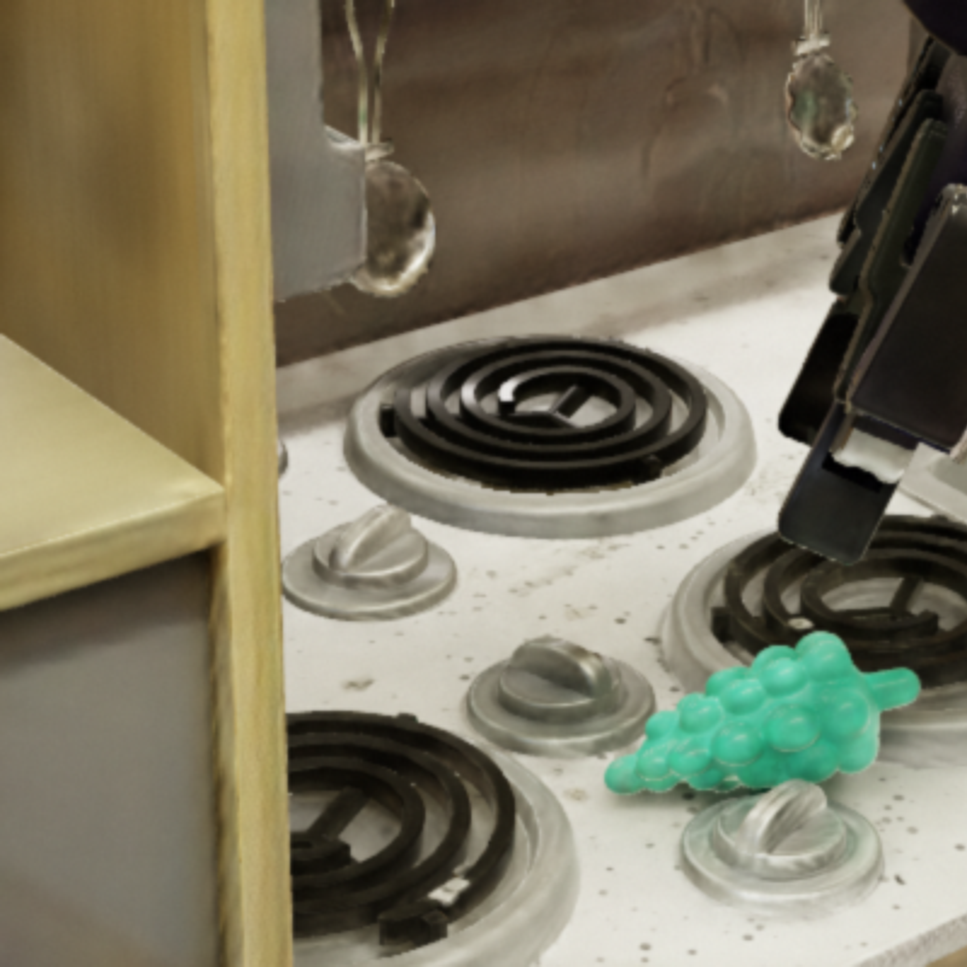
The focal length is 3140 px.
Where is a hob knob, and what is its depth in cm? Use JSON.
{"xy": [569, 687], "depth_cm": 87.2}
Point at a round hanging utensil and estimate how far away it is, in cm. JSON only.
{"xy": [390, 269], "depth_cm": 101.6}
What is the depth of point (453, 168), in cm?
110.0
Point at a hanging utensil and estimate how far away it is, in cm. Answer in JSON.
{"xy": [820, 119], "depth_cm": 113.2}
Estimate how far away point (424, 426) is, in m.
1.02
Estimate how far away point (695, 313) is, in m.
1.14
